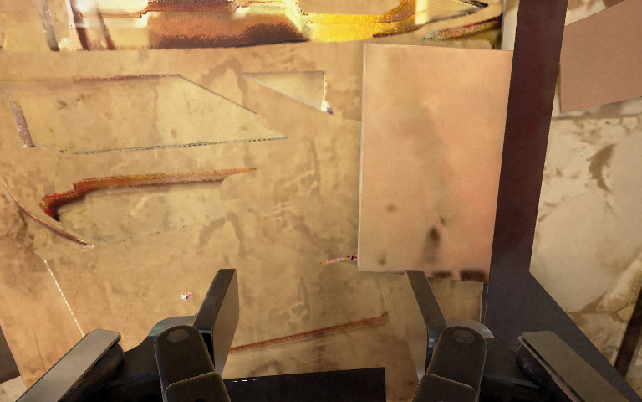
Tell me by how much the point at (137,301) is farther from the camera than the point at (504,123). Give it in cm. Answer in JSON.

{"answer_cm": 5}

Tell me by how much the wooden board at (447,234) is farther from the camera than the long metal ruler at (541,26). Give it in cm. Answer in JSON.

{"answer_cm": 5}

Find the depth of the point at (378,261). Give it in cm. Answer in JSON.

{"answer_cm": 29}

